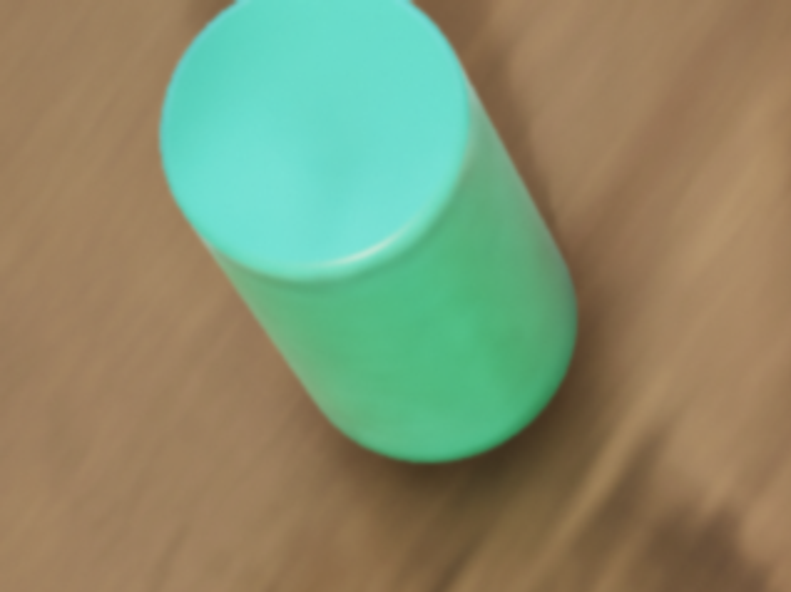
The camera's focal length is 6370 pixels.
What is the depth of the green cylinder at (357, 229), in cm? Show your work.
Real span ≈ 2.8 cm
Opposite edges: (246, 304), (497, 136)
Span in the image = √((497 - 246)² + (304 - 136)²) = 302 px
Depth = focal length · real span / span in the image = 6370 · 2.8 / 302 = 59.1 cm
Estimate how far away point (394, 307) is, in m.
0.58
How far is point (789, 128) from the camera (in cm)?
63.3
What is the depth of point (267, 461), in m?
0.63
